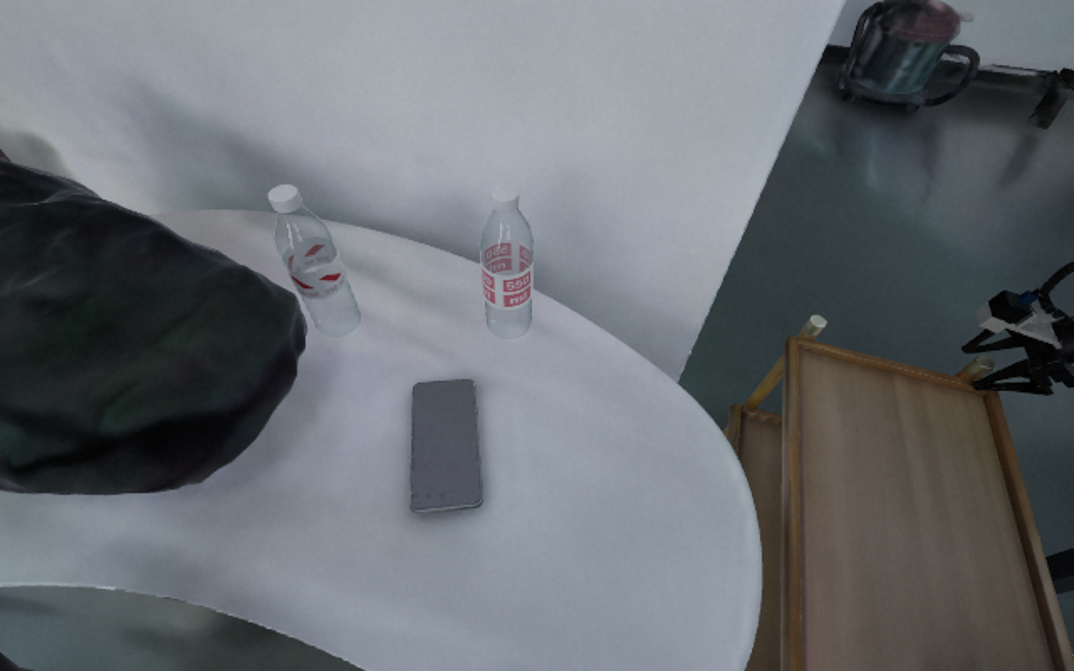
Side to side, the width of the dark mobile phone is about 7.5 cm.
